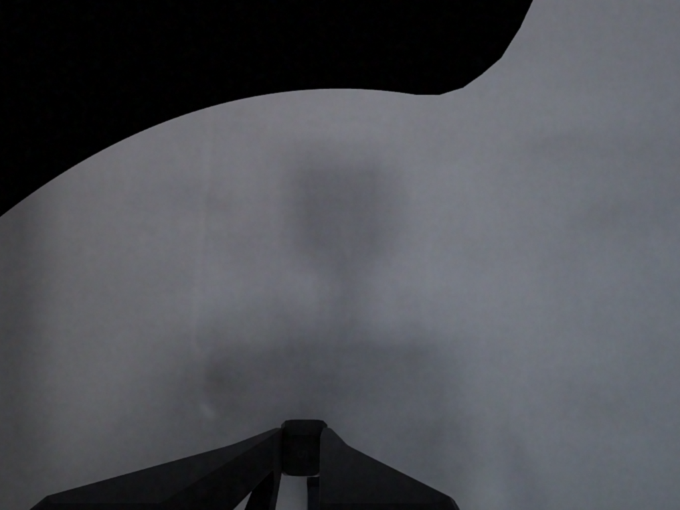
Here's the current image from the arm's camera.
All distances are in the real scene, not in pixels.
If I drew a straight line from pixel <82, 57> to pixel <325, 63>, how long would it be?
~14 mm

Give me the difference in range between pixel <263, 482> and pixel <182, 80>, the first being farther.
About 78 mm further away.

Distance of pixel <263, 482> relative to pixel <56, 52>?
That's roughly 112 mm.

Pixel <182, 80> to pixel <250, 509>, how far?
Close to 110 mm.

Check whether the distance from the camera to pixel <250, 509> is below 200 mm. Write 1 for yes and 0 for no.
1

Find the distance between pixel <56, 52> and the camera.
About 17 mm from the camera.

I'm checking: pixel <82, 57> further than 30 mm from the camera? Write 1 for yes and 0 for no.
0

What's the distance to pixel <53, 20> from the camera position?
It's roughly 19 mm from the lens.

